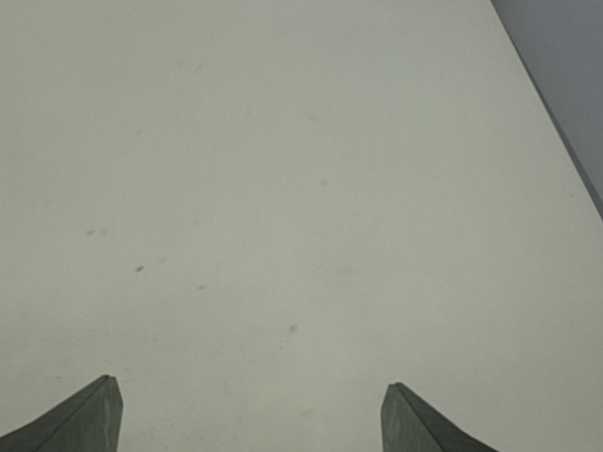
- Say the depth of the surface at (321, 184). (in inches)
= 18.7
- From the camera, how far is the surface at (359, 284) (inches)?
= 16.8
- Compute the depth of the surface at (571, 302) in camera coordinates. (in inches)
= 16.9
- Can you tell how far the surface at (551, 152) is from the camera (inches)?
= 19.8
- Quick one: depth of the surface at (335, 86) (inches)?
= 21.0
